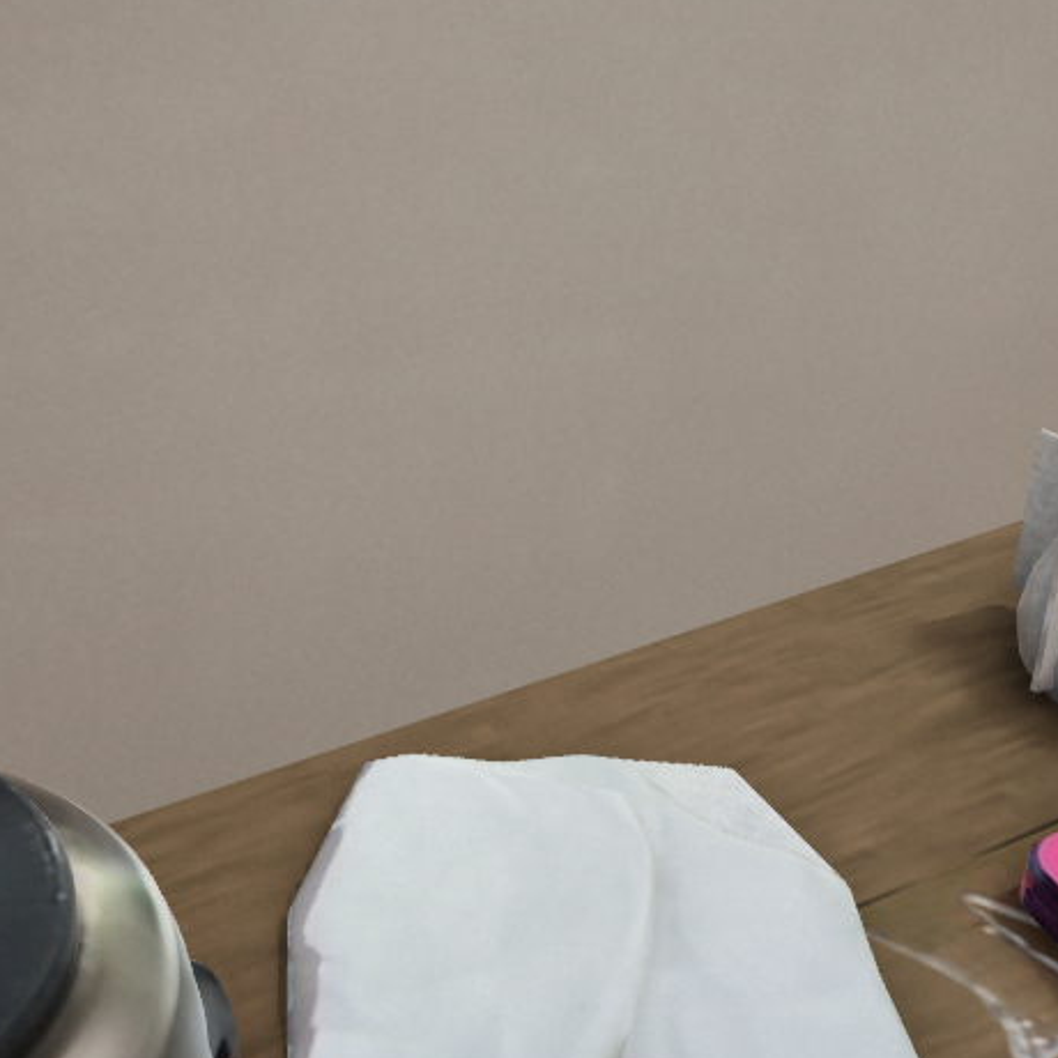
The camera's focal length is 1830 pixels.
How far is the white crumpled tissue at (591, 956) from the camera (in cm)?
39.4
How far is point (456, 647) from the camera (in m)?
0.874
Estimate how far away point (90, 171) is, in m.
0.664
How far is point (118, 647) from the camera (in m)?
0.772
